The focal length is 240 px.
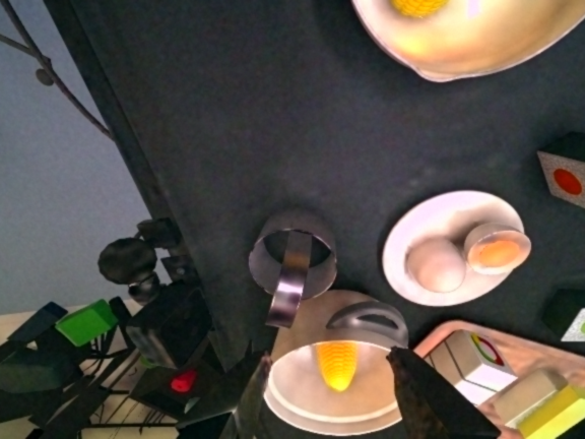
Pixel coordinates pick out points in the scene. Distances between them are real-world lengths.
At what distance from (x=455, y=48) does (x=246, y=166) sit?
137 millimetres

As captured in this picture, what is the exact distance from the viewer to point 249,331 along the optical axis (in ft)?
0.790

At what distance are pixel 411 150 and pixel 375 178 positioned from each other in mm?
29

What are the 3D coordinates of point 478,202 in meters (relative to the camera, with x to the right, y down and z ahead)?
(0.125, -0.011, 0.148)

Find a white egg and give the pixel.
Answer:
[444,258]

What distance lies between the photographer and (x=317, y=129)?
15.3 centimetres

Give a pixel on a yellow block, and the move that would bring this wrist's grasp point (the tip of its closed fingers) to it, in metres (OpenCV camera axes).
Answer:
[579,405], offset (0.237, 0.112, 0.091)

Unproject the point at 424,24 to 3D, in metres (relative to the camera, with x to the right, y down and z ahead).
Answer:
(0.069, -0.101, 0.119)

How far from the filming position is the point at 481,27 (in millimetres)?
114

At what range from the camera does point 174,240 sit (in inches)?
7.79

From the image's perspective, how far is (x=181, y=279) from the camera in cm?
21.9

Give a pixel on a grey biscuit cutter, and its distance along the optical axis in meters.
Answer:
(280,283), 0.121 meters

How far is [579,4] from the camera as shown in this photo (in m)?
0.090

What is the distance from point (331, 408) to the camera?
211mm

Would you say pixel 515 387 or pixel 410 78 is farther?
pixel 515 387

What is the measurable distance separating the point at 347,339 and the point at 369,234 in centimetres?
7.5

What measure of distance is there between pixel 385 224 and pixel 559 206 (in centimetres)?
12.2

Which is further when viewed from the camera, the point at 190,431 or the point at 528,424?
the point at 528,424

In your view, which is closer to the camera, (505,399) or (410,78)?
(410,78)

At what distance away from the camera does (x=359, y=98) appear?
142 millimetres
